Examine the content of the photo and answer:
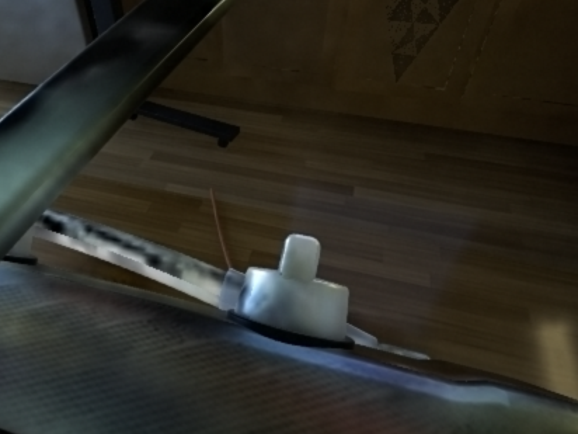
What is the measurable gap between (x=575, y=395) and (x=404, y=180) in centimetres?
82.3

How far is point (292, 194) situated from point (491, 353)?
76.9 cm

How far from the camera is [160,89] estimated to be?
204.8 cm

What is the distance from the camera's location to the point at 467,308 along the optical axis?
129.5 centimetres

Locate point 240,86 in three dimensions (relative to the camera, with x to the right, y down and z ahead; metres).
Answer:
(-0.229, -0.602, 1.984)

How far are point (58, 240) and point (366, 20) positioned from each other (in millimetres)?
1669

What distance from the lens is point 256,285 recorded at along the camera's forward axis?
0.507 feet

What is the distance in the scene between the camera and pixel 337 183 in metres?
1.640

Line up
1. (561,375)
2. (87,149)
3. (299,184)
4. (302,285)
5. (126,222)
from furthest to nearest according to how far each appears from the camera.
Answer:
(299,184)
(126,222)
(561,375)
(302,285)
(87,149)

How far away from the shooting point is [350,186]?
5.362 ft

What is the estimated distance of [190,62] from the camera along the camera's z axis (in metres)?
1.924

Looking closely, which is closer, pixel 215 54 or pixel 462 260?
pixel 462 260

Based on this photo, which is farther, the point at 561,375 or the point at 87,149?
the point at 561,375

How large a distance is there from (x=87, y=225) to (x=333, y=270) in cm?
110.1

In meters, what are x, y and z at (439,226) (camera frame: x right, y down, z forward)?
(0.492, 0.034, 1.520)

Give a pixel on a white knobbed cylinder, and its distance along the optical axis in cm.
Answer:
(307, 305), 14.9 cm

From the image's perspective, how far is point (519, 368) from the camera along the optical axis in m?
1.177

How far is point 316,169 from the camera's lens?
1.691 meters
